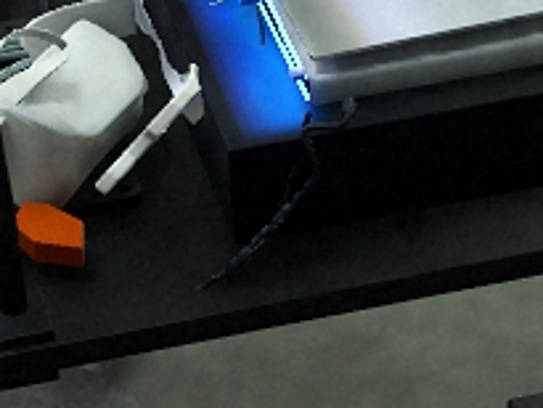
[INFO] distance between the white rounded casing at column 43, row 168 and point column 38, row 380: 18 centimetres.
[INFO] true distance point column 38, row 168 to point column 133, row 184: 10 centimetres.
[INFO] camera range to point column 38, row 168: 219 centimetres.
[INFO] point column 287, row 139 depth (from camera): 215 centimetres.
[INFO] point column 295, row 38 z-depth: 221 centimetres.
